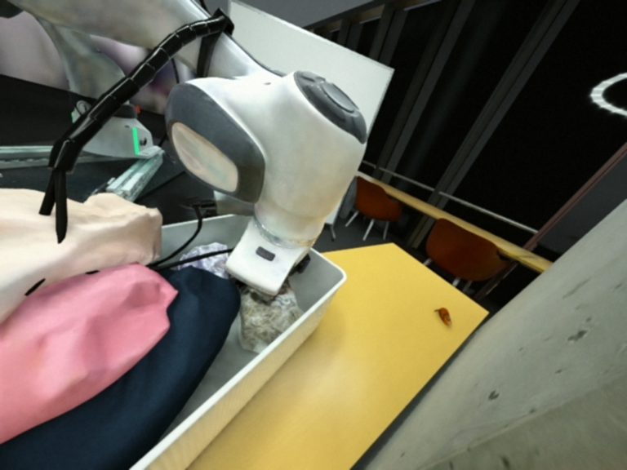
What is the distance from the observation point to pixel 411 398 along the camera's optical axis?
365 millimetres

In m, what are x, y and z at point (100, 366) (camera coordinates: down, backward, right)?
(0.089, -0.127, -0.144)

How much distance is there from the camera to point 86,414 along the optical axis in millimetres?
138

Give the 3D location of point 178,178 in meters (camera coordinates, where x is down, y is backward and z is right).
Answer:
(-0.217, -0.720, -0.517)

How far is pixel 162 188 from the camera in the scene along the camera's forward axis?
619mm

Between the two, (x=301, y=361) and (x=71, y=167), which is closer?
(x=71, y=167)

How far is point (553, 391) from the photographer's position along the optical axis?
10.1 centimetres

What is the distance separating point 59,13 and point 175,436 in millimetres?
379

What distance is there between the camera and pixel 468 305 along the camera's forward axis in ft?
2.285

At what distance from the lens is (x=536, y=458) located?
0.297 ft

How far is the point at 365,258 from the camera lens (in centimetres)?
77.3

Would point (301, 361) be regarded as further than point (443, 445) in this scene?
Yes

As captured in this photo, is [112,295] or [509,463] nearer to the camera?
[509,463]

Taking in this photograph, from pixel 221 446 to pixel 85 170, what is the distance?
0.774m

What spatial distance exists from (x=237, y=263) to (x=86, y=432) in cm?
15.6

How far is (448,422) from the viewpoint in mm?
183

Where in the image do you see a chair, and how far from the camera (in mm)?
(476, 250), 1604 mm

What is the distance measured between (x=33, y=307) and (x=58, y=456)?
0.107 metres
